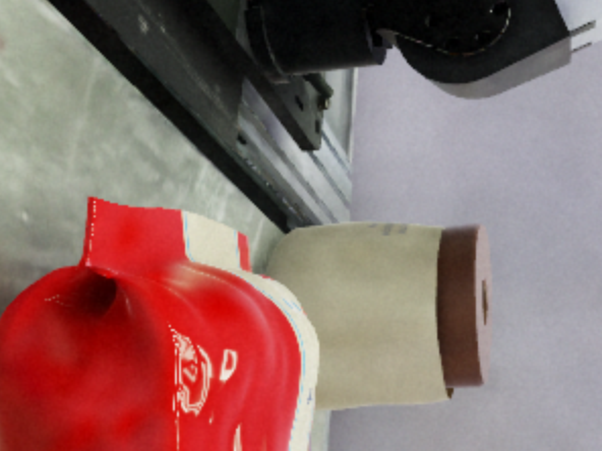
Q: is the camera less than 0.8 meters away from the spot at pixel (409, 263)
(A) No
(B) Yes
A: (B)
Q: Depth comparison between the spot at pixel (430, 413) and the red candy bag at (169, 358): which is farther?
(A) the spot at pixel (430, 413)
(B) the red candy bag at (169, 358)
A: (A)
Q: From the camera, how far is the spot at pixel (312, 269)?
(A) 0.611 meters
(B) 0.934 meters
(C) 0.400 meters
A: (C)
